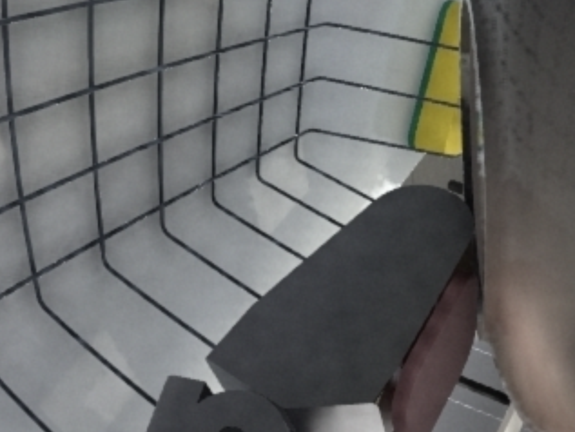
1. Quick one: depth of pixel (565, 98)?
Approx. 80 mm
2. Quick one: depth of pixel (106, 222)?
Approx. 236 mm
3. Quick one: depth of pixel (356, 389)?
Approx. 95 mm
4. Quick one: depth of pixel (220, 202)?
Approx. 291 mm
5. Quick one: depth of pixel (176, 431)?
Approx. 95 mm
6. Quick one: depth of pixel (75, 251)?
Approx. 220 mm
